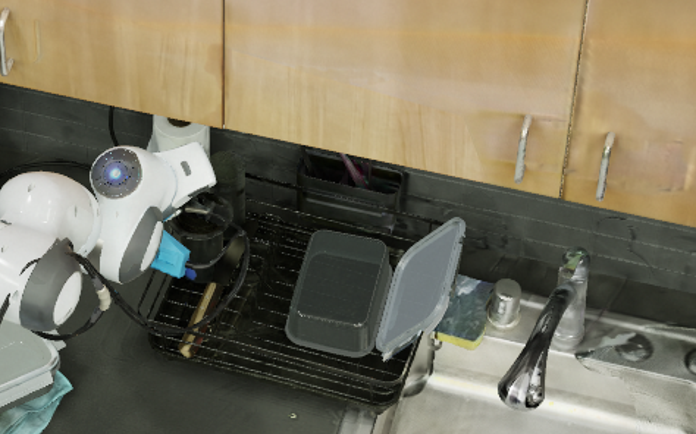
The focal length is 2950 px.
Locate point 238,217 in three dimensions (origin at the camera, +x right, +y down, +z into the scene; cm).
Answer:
(-16.1, 0.1, 435.1)

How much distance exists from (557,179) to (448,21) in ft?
0.985

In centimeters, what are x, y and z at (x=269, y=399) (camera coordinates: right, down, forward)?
(-11.3, 26.3, 425.5)

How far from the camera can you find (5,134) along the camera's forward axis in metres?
4.517

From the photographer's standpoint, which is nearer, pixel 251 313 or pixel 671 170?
pixel 671 170

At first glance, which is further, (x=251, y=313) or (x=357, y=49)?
(x=251, y=313)

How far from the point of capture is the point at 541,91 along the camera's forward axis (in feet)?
12.158

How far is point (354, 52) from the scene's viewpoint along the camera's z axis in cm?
373.4

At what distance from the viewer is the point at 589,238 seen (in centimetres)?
436.8

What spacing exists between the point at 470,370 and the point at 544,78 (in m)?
0.838

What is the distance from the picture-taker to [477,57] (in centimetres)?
368.7

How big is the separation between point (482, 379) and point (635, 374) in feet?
0.800

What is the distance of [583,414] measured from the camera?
4411 millimetres

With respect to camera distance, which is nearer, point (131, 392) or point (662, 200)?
point (662, 200)

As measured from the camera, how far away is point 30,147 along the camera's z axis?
4527 millimetres

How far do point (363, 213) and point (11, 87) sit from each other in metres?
0.567

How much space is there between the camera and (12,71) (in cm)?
392.4
